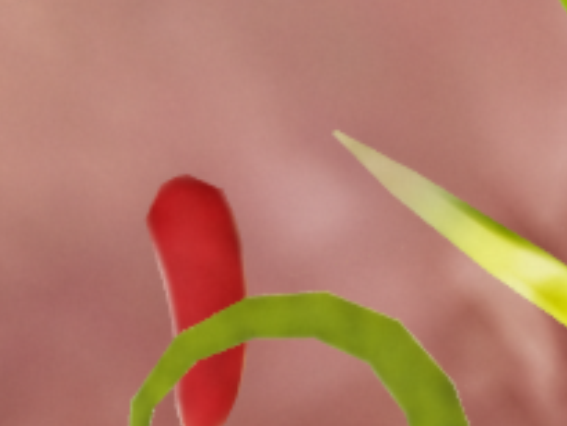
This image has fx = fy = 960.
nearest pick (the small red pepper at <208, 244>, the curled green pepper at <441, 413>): curled green pepper
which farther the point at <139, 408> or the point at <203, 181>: point at <203, 181>
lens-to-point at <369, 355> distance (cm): 15.0
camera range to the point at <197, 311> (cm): 21.2
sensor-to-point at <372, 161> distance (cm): 20.6
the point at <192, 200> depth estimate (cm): 21.0
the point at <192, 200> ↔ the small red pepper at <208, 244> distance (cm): 1.0
